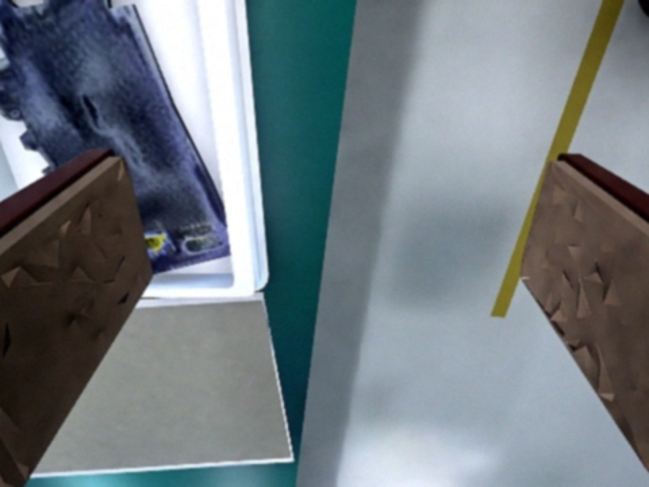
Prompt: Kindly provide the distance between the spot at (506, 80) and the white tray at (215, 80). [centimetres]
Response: About 85.7 cm apart.

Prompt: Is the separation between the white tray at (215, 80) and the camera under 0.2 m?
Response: Yes.

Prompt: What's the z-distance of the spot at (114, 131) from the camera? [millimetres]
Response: About 145 mm from the camera.

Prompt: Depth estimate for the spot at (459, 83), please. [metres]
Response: Close to 0.850 m.

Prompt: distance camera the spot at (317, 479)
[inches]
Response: Looks like 58.6 in.

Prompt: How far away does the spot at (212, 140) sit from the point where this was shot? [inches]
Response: Estimated at 5.9 in.

